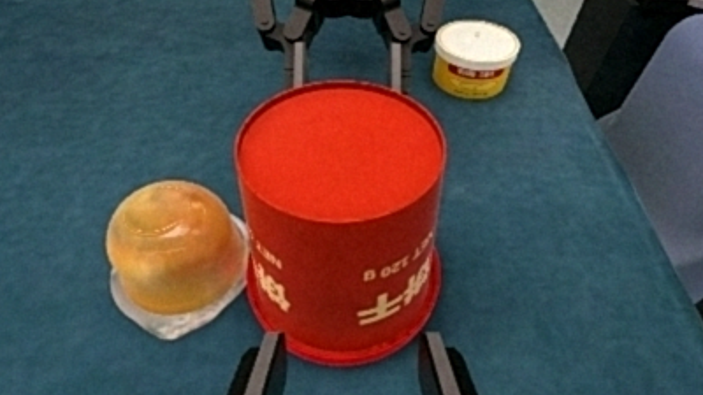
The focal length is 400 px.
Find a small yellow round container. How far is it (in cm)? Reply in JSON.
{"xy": [459, 86], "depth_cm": 37.5}
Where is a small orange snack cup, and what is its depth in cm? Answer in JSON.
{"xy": [152, 230], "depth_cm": 21.3}
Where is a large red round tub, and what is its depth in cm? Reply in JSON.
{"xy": [334, 197], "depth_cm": 15.8}
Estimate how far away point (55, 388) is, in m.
0.213
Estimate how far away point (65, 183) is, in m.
0.307
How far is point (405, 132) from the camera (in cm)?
18.4
